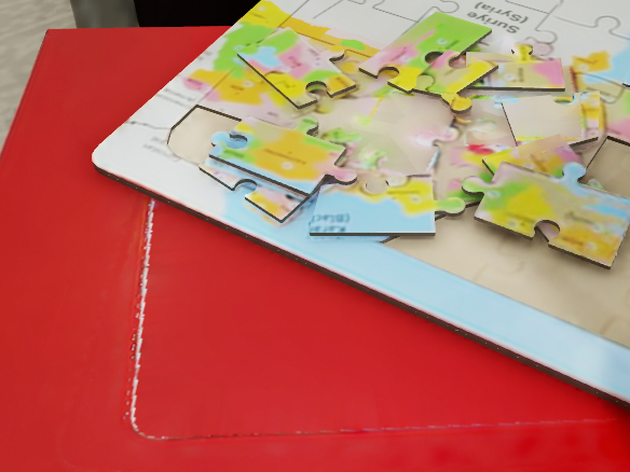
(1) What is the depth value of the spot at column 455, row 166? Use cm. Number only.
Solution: 46.2
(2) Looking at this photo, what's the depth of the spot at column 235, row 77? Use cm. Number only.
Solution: 51.1
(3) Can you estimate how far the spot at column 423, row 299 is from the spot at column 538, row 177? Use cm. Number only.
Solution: 6.9
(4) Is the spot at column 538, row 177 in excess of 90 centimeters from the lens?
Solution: no
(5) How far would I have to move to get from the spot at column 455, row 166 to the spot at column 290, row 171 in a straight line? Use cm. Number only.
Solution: 6.2
